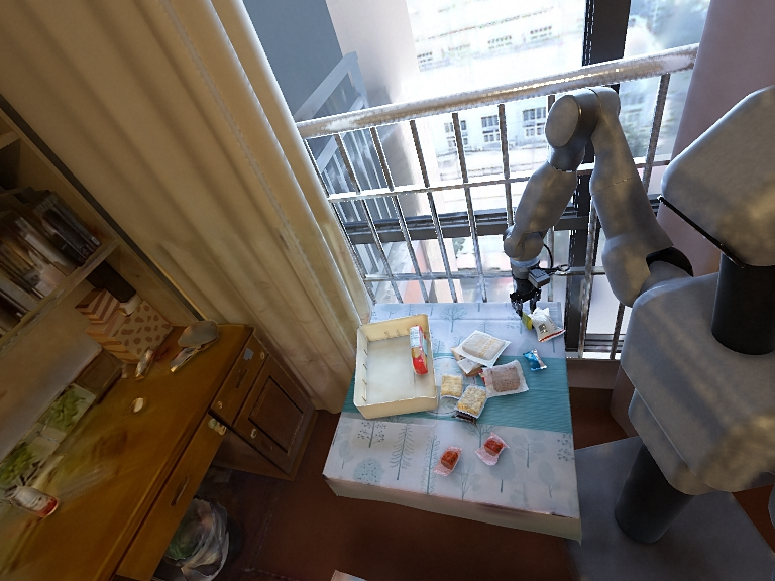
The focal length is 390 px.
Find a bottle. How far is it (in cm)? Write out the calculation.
Position in the image: (43, 507)
Edges: (7, 490), (55, 509)
Apparent size = √((55 - 7)² + (509 - 490)²) = 52 px
Actual size ≈ 14.5 cm
Distance = focal length × actual size / apparent size = 390 × 14.5 / 52 = 108.8 cm
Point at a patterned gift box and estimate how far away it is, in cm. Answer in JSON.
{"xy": [127, 340], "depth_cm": 150.3}
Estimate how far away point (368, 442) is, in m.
1.151
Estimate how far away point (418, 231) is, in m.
1.395
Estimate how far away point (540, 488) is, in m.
0.950
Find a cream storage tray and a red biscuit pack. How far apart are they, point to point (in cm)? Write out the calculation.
Cream storage tray: at (398, 390), depth ≈ 124.3 cm
Red biscuit pack: at (421, 345), depth ≈ 126.7 cm
Gap across the image ≈ 16.1 cm
Depth gap = 126.7 - 124.3 = 2.4 cm
Total distance = √(gap across the image² + depth gap²) = √(16.1² + 2.4²) = 16.3 cm
